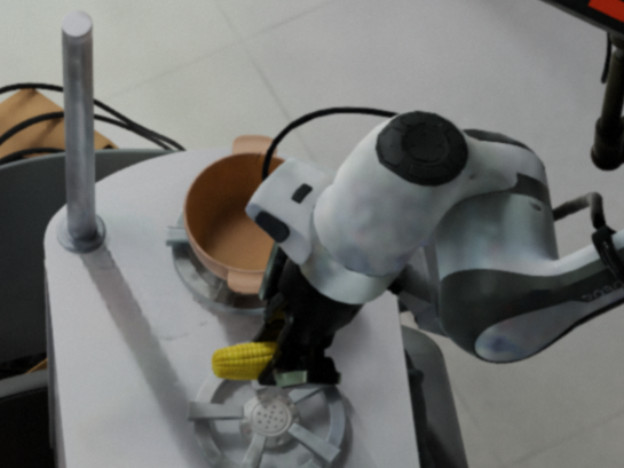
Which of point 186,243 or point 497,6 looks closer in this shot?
point 186,243

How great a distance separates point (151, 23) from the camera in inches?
204.35

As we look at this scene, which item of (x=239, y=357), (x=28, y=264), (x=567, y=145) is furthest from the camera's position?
(x=567, y=145)

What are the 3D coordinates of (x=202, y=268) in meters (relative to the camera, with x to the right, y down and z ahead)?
(-0.096, 0.030, 4.017)

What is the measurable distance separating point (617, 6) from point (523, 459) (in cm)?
112.8

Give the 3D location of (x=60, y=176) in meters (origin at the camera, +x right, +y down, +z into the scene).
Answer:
(-0.231, -0.052, 4.205)

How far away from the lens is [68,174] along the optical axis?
3922 mm

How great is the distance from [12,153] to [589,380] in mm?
718

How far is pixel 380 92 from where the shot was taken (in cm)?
515.9

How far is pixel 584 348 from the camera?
197.18 inches

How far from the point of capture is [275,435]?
3931 mm

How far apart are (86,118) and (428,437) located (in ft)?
1.841

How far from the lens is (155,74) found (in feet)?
16.920

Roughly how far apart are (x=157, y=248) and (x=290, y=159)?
35.0 cm

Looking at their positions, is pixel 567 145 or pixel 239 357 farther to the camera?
pixel 567 145

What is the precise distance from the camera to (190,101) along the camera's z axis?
16.870ft

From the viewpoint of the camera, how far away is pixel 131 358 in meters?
3.972
